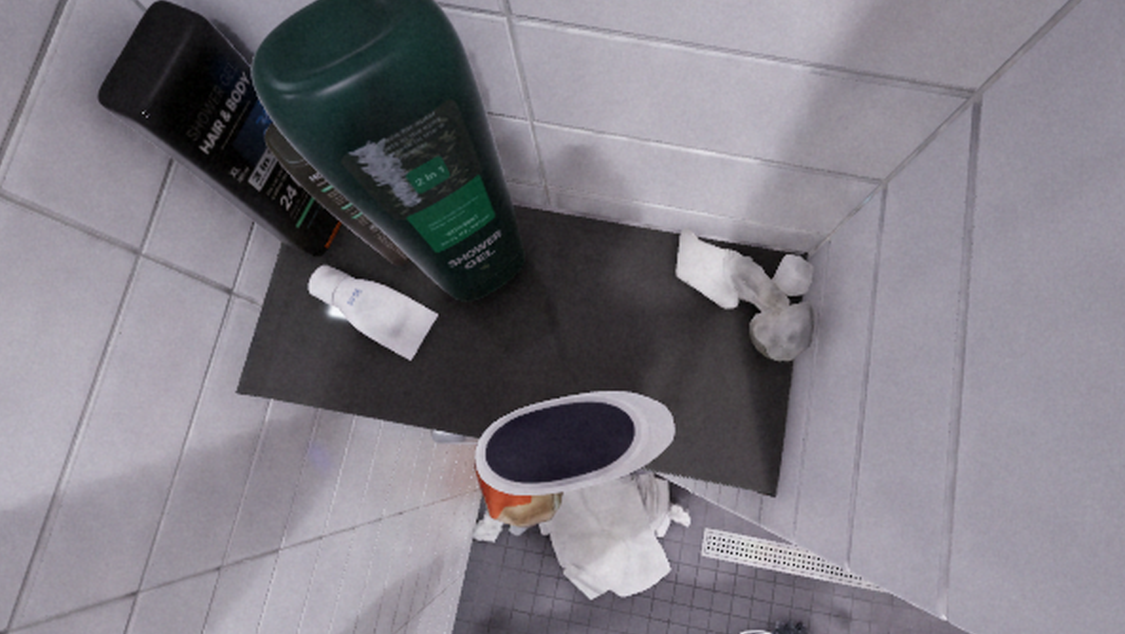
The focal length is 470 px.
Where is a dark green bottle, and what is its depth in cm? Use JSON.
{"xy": [370, 114], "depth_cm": 18.8}
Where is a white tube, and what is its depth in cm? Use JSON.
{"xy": [395, 329], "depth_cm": 38.5}
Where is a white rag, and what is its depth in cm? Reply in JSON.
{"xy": [657, 513], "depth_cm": 123.2}
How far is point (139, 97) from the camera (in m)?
0.244
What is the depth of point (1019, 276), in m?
0.179
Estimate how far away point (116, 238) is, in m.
0.281
